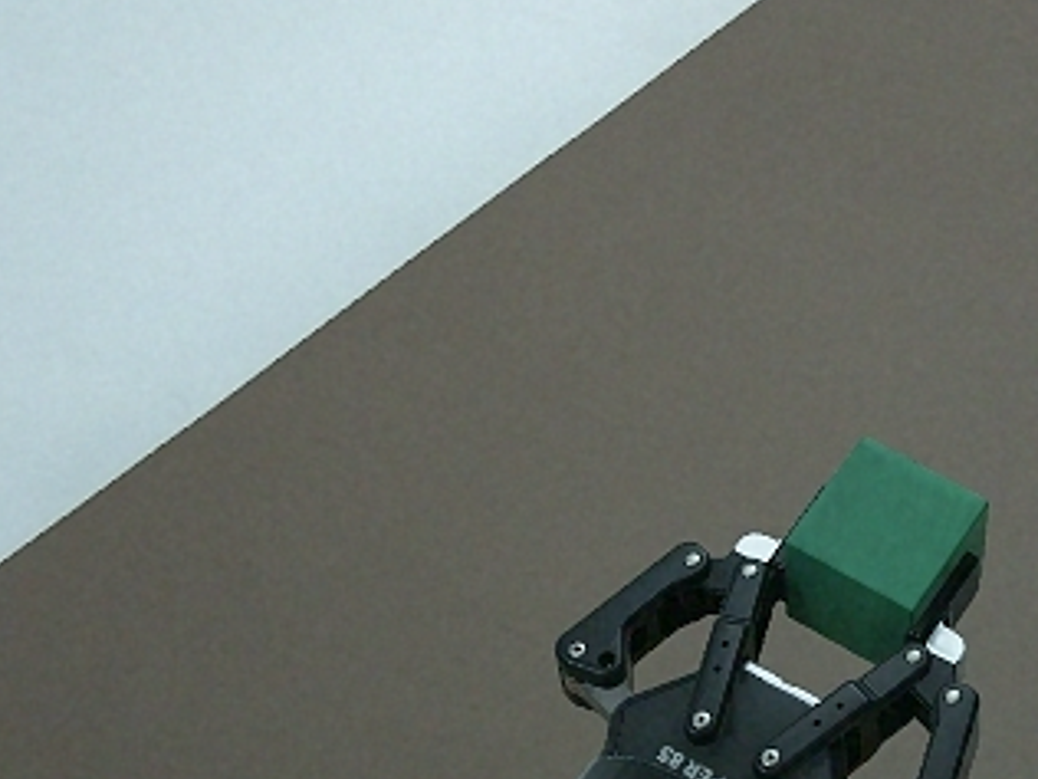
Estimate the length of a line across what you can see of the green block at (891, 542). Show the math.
Real span ≈ 6.7 cm
Edges: (836, 643), (932, 470)
Apparent span = √((932 − 836)² + (643 − 470)²) = 198 px
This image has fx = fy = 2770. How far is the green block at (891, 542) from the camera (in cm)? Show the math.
Distance from the camera = focal length × real span ÷ apparent span = 2770 × 6.7 ÷ 198 = 93.7 cm
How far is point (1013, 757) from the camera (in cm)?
119.4
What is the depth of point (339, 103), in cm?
147.8
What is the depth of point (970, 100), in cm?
151.2
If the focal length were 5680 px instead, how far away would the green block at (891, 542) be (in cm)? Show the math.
Distance from the camera = focal length × real span ÷ apparent span = 5680 × 6.7 ÷ 198 = 192.2 cm
